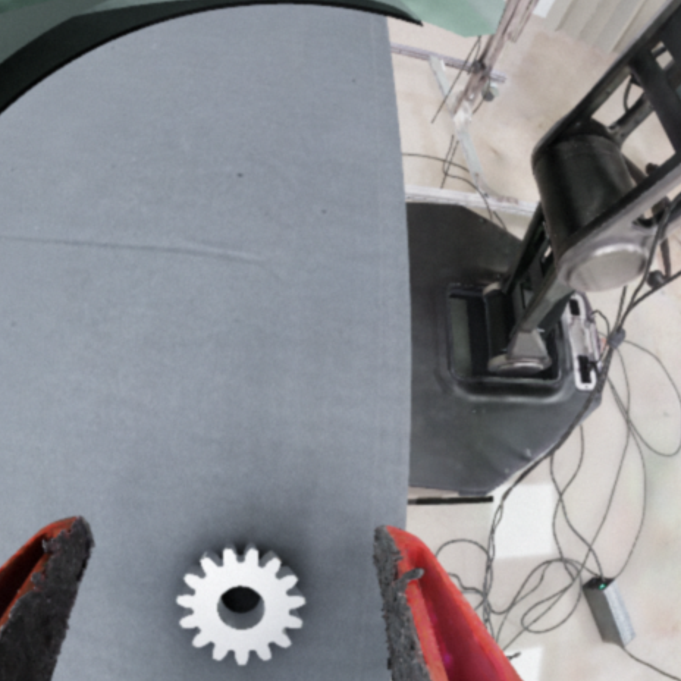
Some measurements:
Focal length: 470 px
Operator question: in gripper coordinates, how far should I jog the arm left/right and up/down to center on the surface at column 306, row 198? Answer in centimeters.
right: 2 centimeters, then up: 8 centimeters

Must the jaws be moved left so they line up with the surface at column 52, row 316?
yes

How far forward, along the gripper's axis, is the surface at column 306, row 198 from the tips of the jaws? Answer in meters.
0.15 meters

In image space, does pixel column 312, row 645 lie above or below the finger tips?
below

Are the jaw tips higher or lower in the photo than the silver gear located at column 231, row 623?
higher

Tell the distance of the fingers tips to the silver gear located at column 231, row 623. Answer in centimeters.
6 centimeters

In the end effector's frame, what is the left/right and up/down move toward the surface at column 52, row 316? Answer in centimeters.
left: 9 centimeters, then up: 3 centimeters

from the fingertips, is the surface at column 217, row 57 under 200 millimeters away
no

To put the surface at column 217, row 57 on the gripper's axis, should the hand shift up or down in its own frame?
up

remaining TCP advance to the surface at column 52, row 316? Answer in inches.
4 inches

